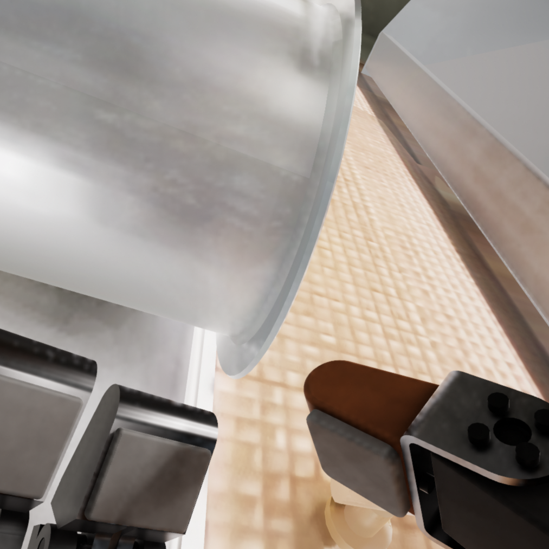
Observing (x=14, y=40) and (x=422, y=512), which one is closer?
(x=422, y=512)

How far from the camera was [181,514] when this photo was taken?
0.412 feet

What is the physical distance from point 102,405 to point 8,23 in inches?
4.76

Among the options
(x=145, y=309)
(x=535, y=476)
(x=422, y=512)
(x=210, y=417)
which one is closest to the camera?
(x=535, y=476)

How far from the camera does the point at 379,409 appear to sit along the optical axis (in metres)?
0.111

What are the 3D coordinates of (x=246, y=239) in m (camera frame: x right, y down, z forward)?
(-0.010, -0.013, 0.184)

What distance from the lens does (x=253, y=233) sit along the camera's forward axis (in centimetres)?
18.3

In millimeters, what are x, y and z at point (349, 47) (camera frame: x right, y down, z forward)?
(27, -80, 179)

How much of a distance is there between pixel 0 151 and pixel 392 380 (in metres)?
0.141

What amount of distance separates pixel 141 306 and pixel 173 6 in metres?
0.119

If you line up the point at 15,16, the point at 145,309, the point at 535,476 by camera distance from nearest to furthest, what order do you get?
the point at 535,476
the point at 15,16
the point at 145,309

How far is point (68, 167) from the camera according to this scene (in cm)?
16.7

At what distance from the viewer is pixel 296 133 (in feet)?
0.589

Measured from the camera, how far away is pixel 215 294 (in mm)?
200

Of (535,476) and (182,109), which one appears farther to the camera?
(182,109)

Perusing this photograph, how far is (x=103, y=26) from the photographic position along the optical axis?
164 millimetres

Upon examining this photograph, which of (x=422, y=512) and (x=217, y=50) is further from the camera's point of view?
(x=217, y=50)

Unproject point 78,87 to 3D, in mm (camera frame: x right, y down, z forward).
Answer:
(-63, -60, 162)

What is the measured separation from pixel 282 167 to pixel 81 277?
9.1cm

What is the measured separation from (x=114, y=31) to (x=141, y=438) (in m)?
0.128

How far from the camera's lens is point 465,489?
0.094 m

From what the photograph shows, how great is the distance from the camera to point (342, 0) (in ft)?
0.685
